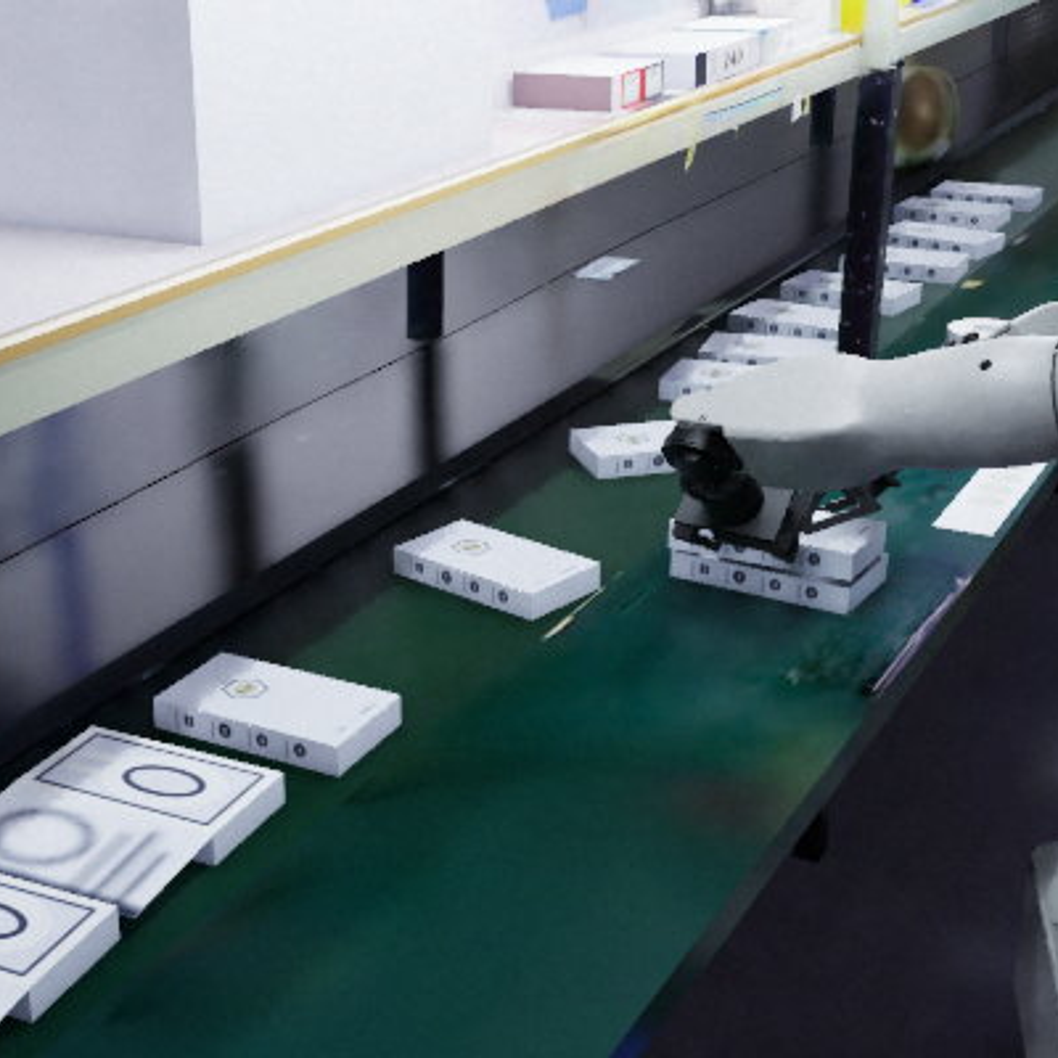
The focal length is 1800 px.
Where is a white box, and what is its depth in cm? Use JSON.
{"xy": [792, 591], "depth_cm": 181.1}
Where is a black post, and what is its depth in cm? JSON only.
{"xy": [868, 133], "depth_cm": 231.6}
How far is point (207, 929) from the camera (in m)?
1.311
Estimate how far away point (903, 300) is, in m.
2.846
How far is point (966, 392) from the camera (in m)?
1.443
